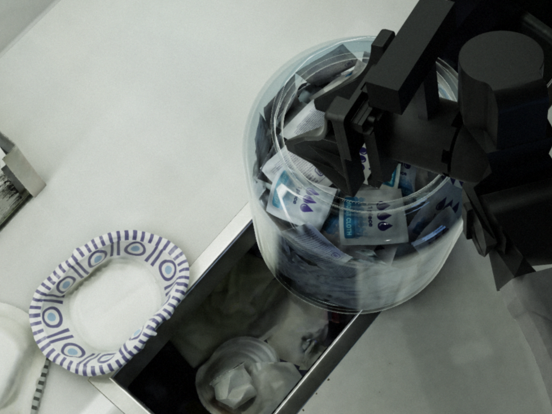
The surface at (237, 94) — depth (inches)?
Looks like 41.7 inches.

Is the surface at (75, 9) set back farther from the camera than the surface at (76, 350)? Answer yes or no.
yes

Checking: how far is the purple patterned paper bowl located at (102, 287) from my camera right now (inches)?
It's about 38.8 inches away.

